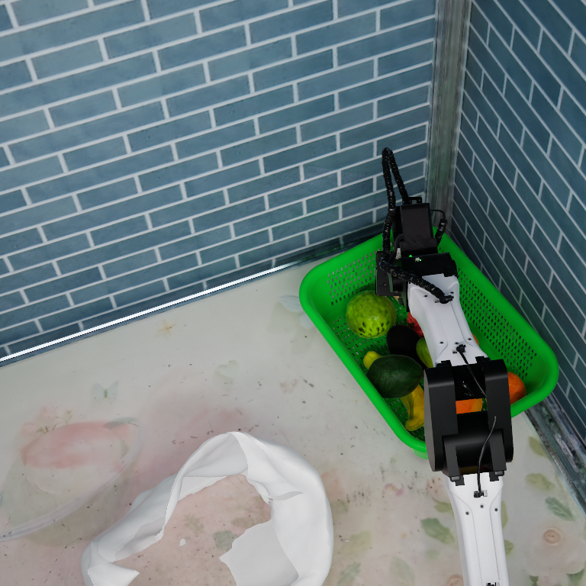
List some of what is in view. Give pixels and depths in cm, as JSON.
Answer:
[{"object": "dark green fruit", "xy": [407, 371], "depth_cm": 137.7}, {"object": "light green custard apple", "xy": [373, 315], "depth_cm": 146.8}, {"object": "white bag", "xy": [301, 556], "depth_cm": 116.9}]

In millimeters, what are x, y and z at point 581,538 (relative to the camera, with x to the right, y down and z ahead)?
(394, 336, 1308)

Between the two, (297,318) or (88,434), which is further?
(297,318)

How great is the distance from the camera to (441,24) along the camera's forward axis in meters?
1.332

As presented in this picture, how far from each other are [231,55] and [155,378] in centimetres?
52.6

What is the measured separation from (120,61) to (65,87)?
7.8 cm

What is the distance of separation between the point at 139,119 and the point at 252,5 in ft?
0.717

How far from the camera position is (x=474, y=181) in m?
1.506

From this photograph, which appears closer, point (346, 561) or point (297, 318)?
point (346, 561)

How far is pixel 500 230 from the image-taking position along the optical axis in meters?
1.466

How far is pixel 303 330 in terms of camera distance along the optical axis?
1544 mm

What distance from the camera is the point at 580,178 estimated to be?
3.819 ft

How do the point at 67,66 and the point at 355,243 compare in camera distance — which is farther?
the point at 355,243

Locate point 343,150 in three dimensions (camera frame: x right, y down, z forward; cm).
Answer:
(7.9, -22.2, 149.1)

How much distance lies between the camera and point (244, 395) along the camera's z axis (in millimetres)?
1478

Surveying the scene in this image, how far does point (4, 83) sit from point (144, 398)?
0.537m

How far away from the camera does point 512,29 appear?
1214mm

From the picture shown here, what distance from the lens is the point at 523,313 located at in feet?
4.881
